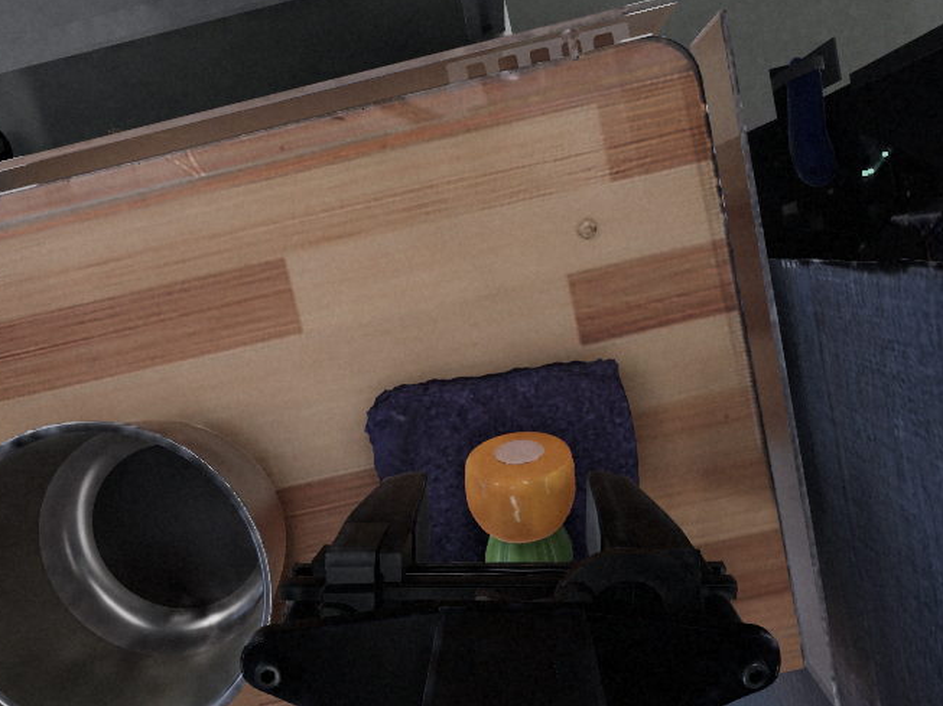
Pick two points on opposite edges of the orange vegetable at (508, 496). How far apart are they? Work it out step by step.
True span ≈ 3.6 cm
Opposite edges: (466, 496), (574, 496)
Apparent span = 574 - 466 = 108 px
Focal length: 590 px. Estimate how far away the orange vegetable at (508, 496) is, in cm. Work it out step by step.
Depth = focal length × true span / apparent span = 590 × 3.6 / 108 = 19.7 cm
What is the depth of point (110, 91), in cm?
73.4
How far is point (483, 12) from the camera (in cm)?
60.6
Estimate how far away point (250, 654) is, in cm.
11.1
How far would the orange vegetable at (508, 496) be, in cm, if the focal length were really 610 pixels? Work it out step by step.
Depth = focal length × true span / apparent span = 610 × 3.6 / 108 = 20.3 cm
